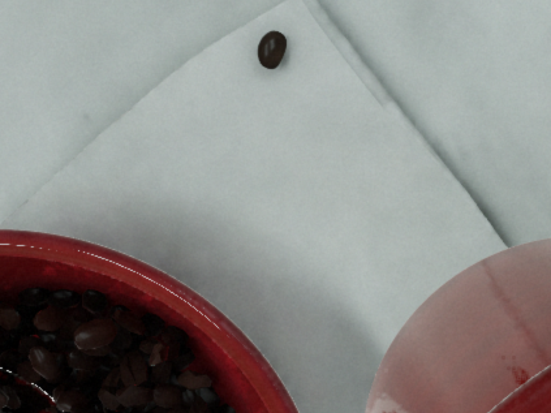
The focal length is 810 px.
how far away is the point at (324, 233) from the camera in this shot about 25.6 cm
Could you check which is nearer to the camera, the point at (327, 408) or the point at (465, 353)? the point at (465, 353)
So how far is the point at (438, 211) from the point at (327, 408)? about 7.4 cm
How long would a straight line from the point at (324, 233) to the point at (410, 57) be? about 6.1 cm
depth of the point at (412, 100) about 25.4 cm
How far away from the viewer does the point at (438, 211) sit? about 25.0 cm
